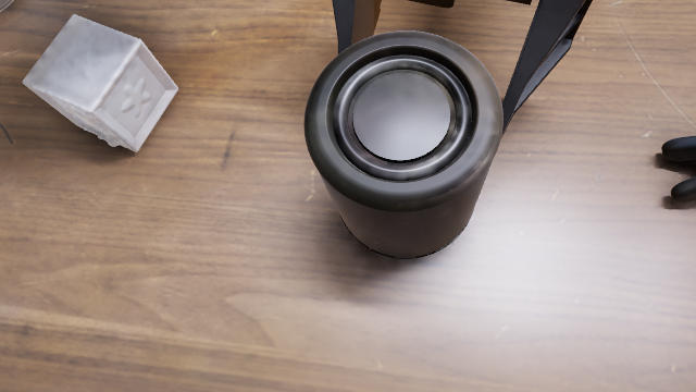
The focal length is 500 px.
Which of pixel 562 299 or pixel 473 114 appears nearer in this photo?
pixel 473 114

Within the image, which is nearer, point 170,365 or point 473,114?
point 473,114

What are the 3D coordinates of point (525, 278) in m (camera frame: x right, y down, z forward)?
(0.096, 0.045, 0.272)

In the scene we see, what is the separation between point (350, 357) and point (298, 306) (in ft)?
0.131

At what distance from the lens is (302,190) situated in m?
0.304

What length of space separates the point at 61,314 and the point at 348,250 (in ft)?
0.565

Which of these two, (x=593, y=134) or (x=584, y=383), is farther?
(x=593, y=134)

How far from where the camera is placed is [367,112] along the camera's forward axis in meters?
0.203

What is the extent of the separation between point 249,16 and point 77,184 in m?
0.162

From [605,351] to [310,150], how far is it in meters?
0.184

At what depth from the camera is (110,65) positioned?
0.288 metres

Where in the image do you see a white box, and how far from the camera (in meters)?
(111, 76), 0.282 meters

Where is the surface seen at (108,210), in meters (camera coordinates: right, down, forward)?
(-0.150, 0.009, 0.313)

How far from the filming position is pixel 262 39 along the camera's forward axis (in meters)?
0.346

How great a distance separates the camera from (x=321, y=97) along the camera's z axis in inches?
8.04

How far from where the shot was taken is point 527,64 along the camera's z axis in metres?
0.217

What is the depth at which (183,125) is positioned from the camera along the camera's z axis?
0.329 meters

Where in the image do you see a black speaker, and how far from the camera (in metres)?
(398, 137), 0.198 metres

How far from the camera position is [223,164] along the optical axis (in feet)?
1.036
